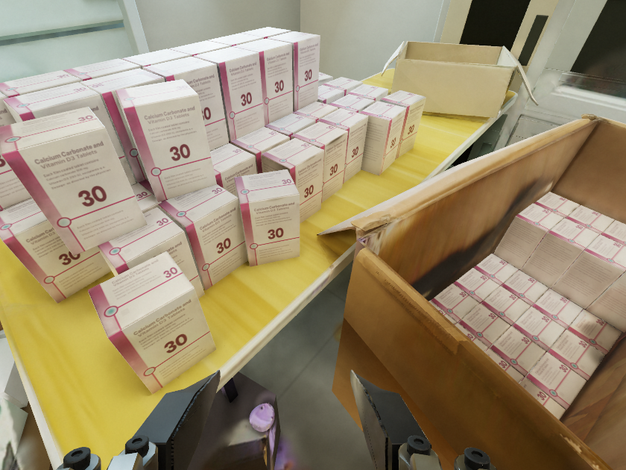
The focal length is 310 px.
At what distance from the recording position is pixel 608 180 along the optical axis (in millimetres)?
551

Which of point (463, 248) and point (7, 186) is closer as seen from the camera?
point (7, 186)

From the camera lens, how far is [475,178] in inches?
15.64

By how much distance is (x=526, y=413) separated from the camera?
20.6 centimetres

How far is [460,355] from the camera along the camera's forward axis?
233mm

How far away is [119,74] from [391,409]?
1.207ft

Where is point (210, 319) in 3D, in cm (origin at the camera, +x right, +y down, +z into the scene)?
(-10.5, 8.6, 31.4)

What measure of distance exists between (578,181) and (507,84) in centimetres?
23.2

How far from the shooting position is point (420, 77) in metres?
0.686

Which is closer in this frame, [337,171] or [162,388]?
[162,388]

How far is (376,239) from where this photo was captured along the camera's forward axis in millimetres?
325

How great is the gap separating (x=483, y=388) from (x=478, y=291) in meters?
0.370

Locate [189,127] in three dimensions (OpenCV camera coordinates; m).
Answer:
(-0.113, -0.098, 0.275)

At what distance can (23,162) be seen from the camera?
19.1 cm

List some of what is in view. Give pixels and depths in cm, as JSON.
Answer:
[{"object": "medicine box", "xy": [397, 99], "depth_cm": 51.8}]

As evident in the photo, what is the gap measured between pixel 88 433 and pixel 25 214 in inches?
8.09

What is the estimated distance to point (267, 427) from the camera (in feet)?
1.932

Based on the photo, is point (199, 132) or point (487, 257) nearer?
point (199, 132)
